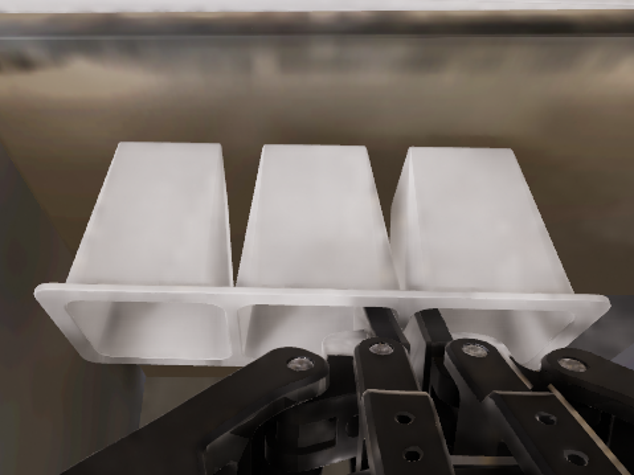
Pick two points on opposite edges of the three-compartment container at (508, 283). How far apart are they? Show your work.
Physical size: about 12.1 cm
Opposite edges: (76, 252), (559, 260)
Size in the image = sqrt((559 - 76)^2 + (260 - 252)^2) = 483 px
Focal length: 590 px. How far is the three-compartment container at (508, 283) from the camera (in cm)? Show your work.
Distance = focal length * physical size / size in the image = 590 * 12.1 / 483 = 14.8 cm
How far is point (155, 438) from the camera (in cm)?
9.3
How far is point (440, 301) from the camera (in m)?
0.14
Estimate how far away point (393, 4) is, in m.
0.15
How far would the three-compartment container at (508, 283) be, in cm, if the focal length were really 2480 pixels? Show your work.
Distance = focal length * physical size / size in the image = 2480 * 12.1 / 483 = 62.1 cm
